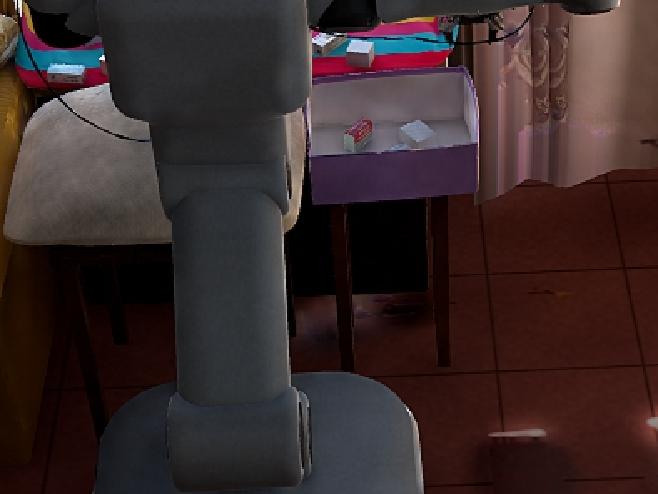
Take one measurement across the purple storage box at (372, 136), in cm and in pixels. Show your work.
Physical size ≈ 33.2 cm
Edges: (307, 142), (479, 127)
Apparent size = √((479 - 307)² + (142 - 127)²) = 173 px
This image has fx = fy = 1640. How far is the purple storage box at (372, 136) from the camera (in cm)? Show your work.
Depth = focal length · physical size / apparent size = 1640 · 33.2 / 173 = 314.7 cm
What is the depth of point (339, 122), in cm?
318.9
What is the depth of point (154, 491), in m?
2.80
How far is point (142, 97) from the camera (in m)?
2.39
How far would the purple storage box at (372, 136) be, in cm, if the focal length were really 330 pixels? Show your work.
Depth = focal length · physical size / apparent size = 330 · 33.2 / 173 = 63.3 cm
